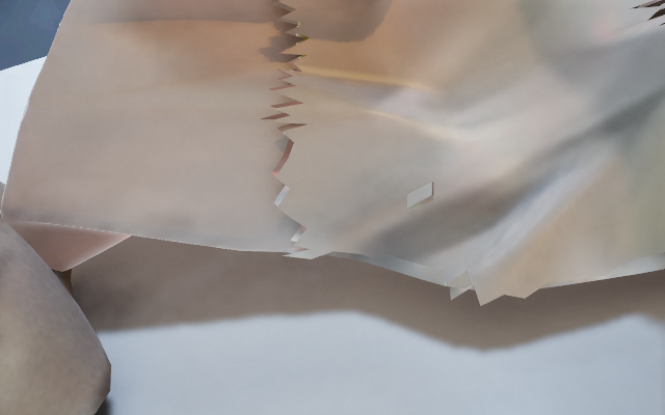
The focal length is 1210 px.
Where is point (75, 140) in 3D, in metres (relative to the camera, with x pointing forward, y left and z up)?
(0.409, 0.087, 0.023)

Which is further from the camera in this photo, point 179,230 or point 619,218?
point 179,230

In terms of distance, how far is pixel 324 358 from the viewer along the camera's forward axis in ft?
1.210

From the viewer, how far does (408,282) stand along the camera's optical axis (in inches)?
16.07

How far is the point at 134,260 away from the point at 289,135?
0.115m

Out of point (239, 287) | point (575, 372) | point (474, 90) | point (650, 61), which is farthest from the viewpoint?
point (239, 287)

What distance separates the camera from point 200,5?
0.416 m

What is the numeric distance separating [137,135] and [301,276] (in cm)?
7.7

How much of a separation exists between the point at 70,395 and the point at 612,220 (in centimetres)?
16.4

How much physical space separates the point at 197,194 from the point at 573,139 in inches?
4.86

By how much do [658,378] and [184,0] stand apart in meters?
0.203

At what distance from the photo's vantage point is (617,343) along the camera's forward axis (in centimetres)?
34.4

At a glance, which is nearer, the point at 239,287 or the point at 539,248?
the point at 539,248

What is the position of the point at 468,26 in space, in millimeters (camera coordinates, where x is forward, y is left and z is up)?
(397, -45, 60)

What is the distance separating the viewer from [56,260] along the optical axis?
44.6 centimetres

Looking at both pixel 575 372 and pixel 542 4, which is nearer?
pixel 575 372

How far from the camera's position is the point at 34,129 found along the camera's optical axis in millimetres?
413

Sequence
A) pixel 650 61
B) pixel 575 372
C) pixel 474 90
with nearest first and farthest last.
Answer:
pixel 575 372
pixel 650 61
pixel 474 90

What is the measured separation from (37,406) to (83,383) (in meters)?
0.015

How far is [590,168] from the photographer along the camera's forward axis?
0.357 metres

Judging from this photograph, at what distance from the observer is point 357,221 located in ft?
1.281

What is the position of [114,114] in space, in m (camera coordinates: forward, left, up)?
(0.408, 0.073, 0.031)

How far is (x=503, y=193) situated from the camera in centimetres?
37.4
